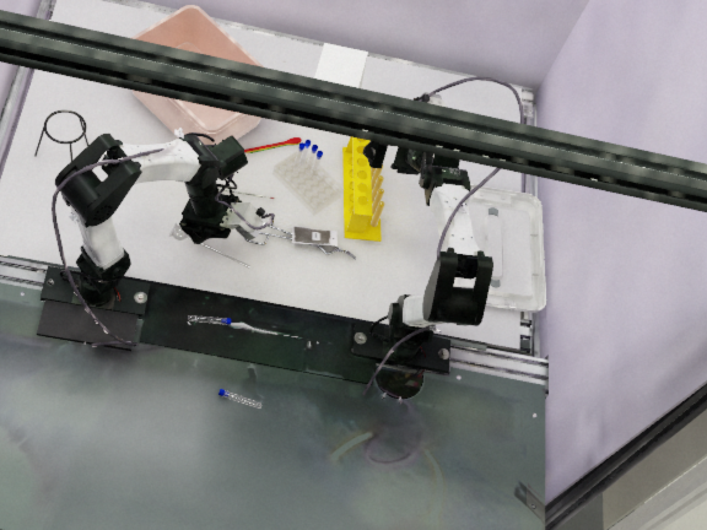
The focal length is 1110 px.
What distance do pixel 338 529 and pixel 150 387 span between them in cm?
43.6

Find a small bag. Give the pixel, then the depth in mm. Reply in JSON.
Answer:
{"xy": [308, 233], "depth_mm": 2288}

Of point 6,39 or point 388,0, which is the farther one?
point 388,0

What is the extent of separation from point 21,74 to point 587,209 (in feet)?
4.083

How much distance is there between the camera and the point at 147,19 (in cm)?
251.1

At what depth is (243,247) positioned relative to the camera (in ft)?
7.416

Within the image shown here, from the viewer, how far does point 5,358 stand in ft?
6.640

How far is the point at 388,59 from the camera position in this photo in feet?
8.623

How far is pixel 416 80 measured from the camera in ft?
8.487

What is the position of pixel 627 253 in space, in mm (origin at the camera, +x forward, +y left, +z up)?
(1978, -486, 21)

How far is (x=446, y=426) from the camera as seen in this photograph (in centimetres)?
215.5

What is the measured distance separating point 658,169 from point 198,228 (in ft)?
3.456

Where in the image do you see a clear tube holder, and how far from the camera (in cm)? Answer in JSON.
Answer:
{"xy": [293, 173], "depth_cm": 233.9}

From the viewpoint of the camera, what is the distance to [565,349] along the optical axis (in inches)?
86.17

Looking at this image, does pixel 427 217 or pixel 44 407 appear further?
pixel 427 217

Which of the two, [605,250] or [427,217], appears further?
[427,217]

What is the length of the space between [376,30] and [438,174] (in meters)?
0.723

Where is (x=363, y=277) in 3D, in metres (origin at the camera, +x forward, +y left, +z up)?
(2.285, -0.021, -0.027)

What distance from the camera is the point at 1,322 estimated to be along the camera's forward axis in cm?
205.9
